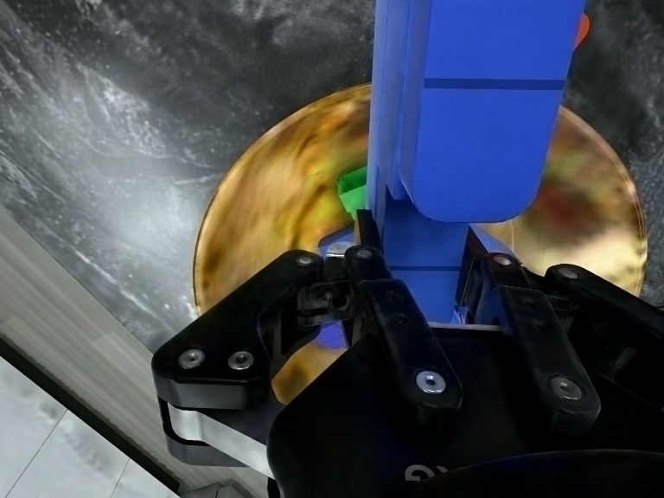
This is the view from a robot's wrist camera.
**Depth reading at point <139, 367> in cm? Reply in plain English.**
Close to 182 cm.

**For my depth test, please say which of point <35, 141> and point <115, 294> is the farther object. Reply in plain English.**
Farther: point <115, 294>

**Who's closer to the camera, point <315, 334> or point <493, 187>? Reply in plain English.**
I'd say point <493, 187>.

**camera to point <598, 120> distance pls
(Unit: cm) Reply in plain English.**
Depth: 33 cm.

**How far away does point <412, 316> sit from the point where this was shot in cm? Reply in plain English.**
Estimated at 9 cm.

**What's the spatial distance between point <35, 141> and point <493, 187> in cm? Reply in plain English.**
~40 cm

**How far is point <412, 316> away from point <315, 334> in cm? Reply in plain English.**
Roughly 4 cm.

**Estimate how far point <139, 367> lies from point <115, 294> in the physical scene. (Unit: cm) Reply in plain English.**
I'd say 160 cm.

